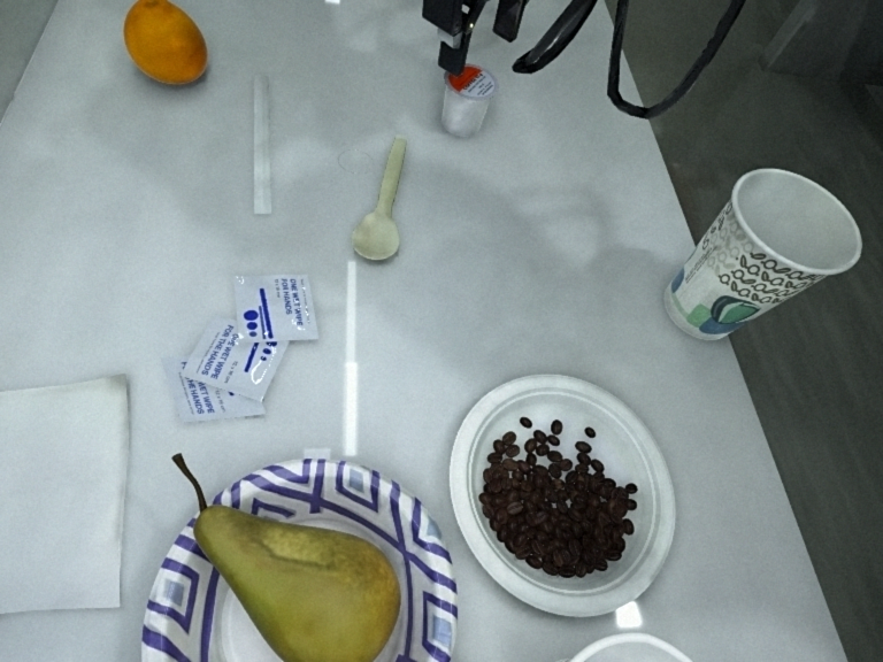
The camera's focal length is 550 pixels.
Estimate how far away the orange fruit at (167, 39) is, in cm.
46.6
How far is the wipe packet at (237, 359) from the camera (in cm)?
36.9
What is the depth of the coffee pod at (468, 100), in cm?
50.0
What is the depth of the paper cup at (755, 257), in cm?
38.5
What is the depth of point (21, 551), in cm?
29.3
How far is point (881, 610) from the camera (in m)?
1.243
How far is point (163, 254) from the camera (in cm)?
39.9
